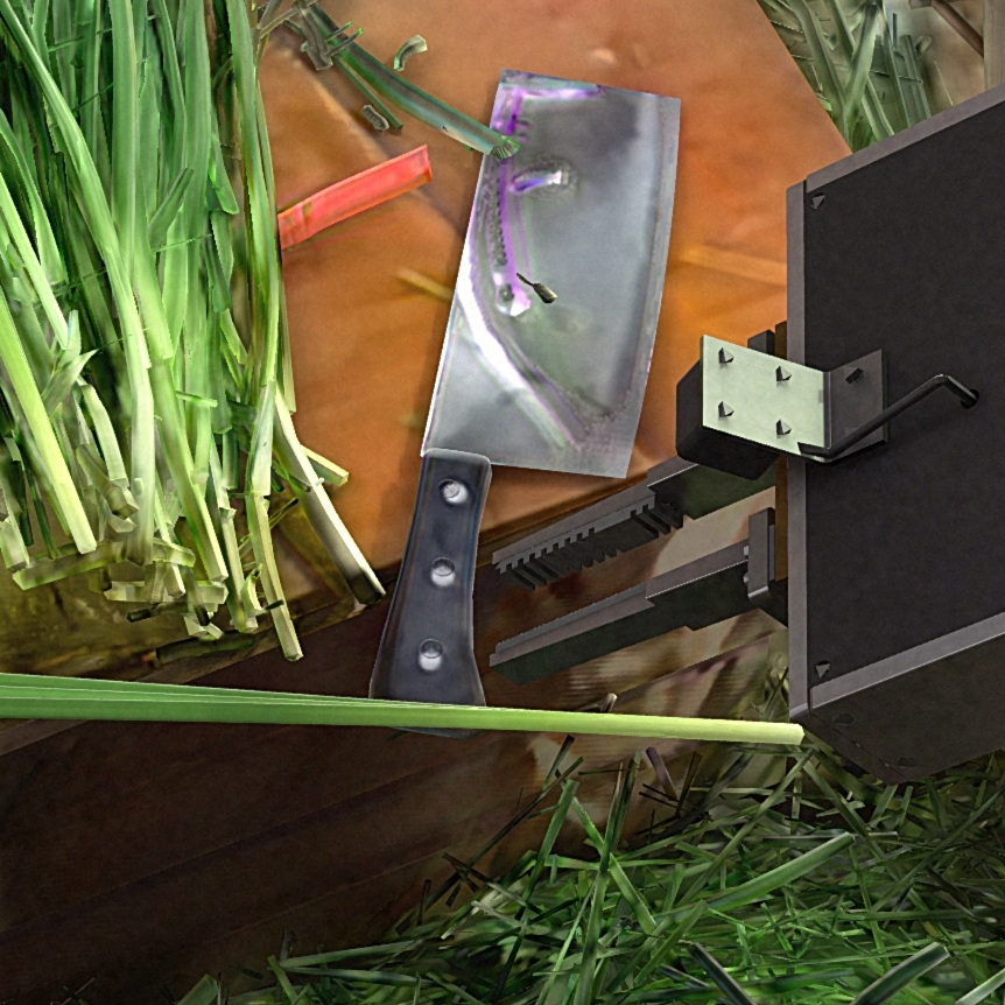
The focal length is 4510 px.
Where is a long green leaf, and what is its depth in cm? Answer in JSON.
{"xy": [134, 696], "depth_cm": 122.7}
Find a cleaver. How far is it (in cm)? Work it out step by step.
Position in the image: (564, 382)
Edges: (436, 380), (637, 423)
Span in pixels = √((637 - 436)² + (423 - 380)²) = 206 px
Physical span ≈ 6.7 cm
Depth = focal length × physical span / span in pixels = 4510 × 6.7 / 206 = 146.7 cm
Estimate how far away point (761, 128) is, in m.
1.525
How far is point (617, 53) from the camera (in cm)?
154.3
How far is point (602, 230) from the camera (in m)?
1.496
